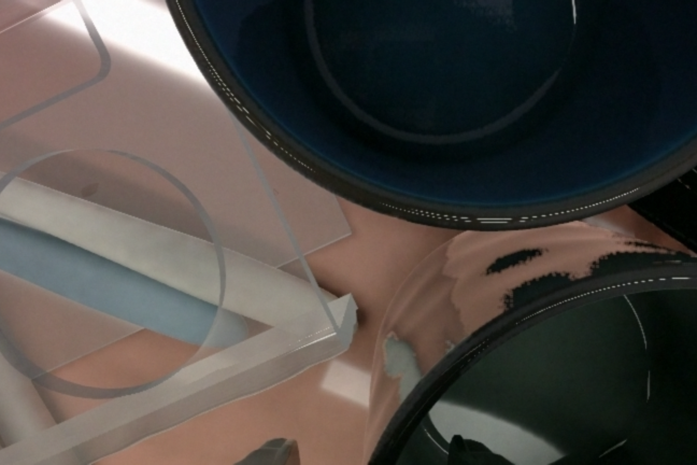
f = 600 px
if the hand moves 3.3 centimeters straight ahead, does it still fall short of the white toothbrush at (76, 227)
yes
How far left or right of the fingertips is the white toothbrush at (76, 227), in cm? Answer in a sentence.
Centering the tool tip on the white toothbrush at (76, 227) calls for a sideways translation of 7 centimeters to the left.
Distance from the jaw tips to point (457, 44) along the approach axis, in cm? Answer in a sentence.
Along the tool axis, point (457, 44) sits beyond the tool tip by 9 centimeters.
